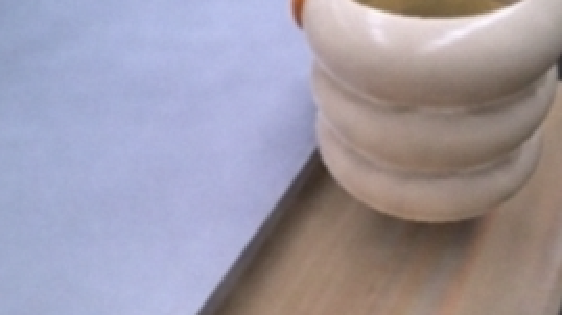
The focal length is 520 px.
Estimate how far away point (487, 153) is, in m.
0.188
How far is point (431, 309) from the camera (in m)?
0.237
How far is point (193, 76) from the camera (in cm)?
35.7
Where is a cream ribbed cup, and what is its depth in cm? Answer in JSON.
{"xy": [458, 126], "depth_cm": 18.1}
